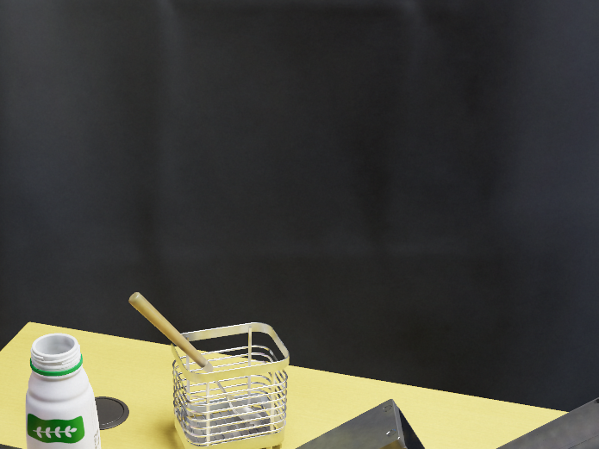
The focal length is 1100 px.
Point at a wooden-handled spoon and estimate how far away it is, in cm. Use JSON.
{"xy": [192, 354], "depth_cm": 102.3}
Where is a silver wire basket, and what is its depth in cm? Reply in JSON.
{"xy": [233, 429], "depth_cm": 106.5}
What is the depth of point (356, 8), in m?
1.42
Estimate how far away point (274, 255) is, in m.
1.61
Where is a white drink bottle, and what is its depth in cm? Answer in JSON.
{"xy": [76, 420], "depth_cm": 84.2}
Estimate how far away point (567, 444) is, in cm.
54.3
